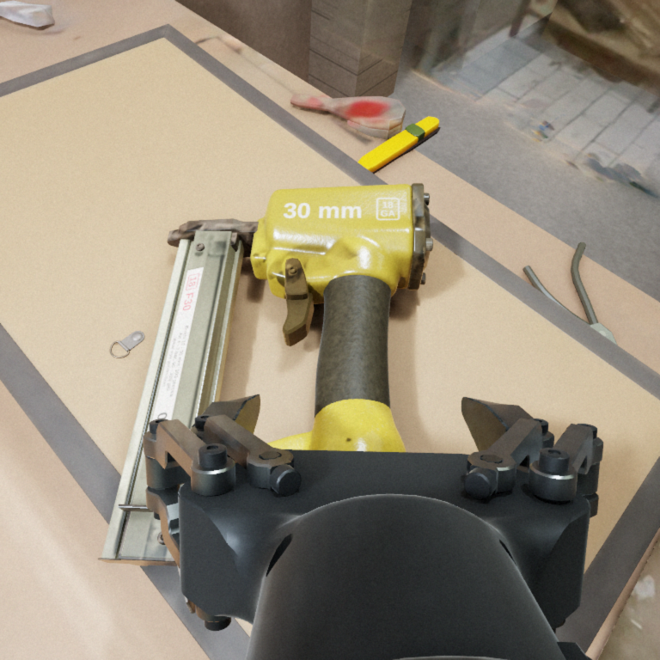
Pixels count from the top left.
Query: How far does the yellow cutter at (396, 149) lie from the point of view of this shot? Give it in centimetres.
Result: 55.9 cm.
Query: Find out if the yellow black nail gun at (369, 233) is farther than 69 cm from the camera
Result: No.
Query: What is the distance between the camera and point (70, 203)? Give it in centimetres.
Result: 37.6 cm.
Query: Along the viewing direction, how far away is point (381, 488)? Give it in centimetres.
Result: 12.0 cm.
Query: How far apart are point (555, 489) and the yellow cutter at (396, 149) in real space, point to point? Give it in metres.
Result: 0.503 m.
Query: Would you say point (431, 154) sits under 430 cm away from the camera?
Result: Yes.
